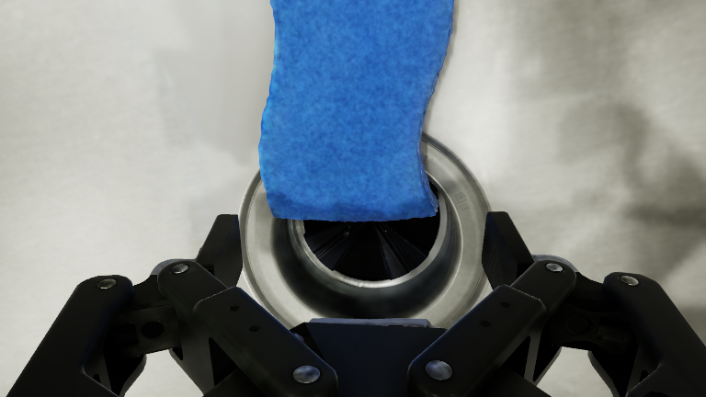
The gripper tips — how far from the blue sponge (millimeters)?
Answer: 46 millimetres
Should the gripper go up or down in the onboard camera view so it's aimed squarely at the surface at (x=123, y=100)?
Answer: up
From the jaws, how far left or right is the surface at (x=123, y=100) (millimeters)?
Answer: 105 millimetres left
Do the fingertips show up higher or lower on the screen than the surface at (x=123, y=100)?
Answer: lower
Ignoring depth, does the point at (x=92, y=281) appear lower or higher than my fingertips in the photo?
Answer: lower
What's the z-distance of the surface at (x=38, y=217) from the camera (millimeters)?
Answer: 254 millimetres
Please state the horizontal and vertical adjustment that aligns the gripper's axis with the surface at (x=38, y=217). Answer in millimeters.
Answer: 155 millimetres left; 23 millimetres down
